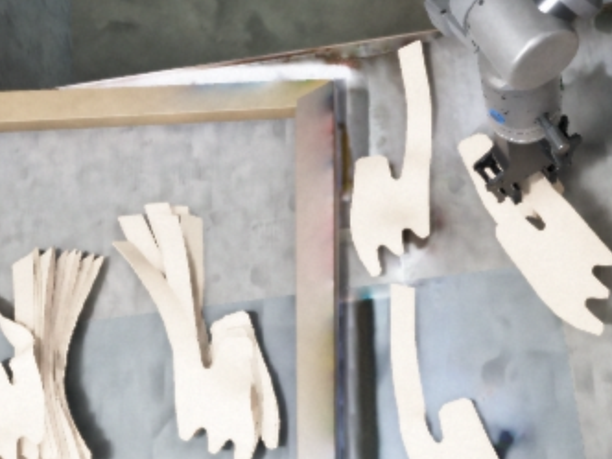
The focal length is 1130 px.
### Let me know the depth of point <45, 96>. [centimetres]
114.3 centimeters

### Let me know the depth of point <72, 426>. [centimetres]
101.6 centimeters

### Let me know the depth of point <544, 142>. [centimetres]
90.5 centimeters

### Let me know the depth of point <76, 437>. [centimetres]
101.2 centimeters

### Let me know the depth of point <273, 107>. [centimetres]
109.3 centimeters

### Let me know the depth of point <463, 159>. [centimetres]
106.8 centimeters

